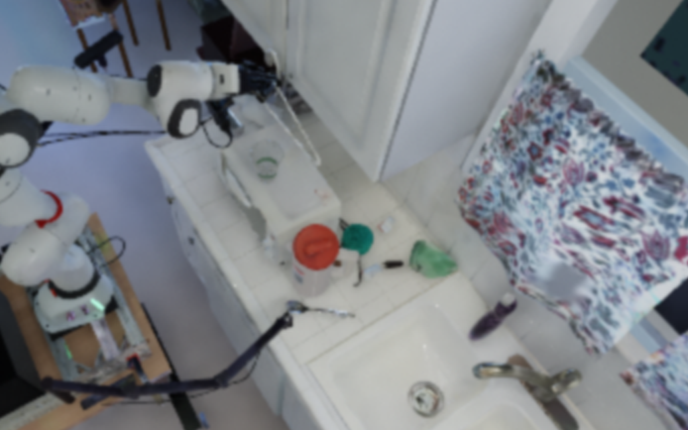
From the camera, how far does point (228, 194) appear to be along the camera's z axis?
1.77 m

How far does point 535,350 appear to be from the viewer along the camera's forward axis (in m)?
1.58

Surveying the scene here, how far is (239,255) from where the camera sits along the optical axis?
1664mm

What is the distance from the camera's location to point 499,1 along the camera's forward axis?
38.79 inches

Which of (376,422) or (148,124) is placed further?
(148,124)

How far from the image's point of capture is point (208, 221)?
1714 millimetres

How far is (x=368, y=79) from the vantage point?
1.10 m

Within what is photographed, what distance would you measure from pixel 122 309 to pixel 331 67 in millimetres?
931

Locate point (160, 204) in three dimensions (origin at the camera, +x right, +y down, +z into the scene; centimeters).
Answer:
(-96.4, -4.9, 276.5)

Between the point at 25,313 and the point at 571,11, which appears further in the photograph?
the point at 25,313

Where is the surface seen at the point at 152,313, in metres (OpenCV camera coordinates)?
(-0.906, 0.467, 2.454)

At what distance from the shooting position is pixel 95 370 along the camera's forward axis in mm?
1422

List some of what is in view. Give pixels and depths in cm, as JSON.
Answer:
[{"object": "purple soap bottle", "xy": [497, 319], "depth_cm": 148.6}]

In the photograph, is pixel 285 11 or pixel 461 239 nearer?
pixel 285 11

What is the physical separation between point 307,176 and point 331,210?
12.9cm

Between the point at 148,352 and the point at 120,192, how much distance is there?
153.4cm

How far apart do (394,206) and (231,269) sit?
0.58 m

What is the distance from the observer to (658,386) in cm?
117.2
